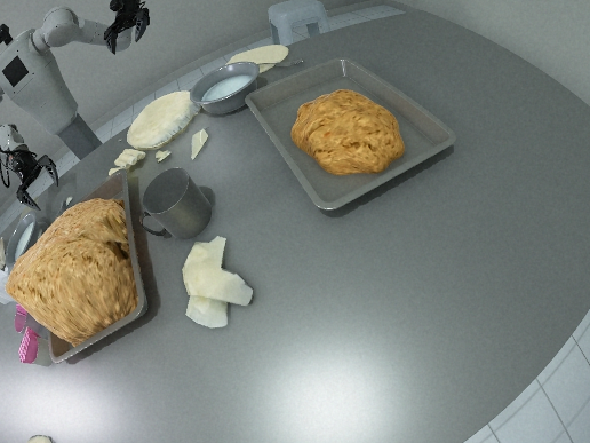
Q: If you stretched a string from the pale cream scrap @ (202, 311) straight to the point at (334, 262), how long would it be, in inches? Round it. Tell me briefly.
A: About 8 inches, straight-line.
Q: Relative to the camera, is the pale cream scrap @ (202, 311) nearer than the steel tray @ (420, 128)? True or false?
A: true
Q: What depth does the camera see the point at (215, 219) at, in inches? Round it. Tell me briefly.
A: Maybe 19 inches.
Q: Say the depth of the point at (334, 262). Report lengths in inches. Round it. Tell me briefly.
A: Depth: 15 inches.
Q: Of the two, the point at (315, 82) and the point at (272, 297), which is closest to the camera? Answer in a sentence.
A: I'd say the point at (272, 297).
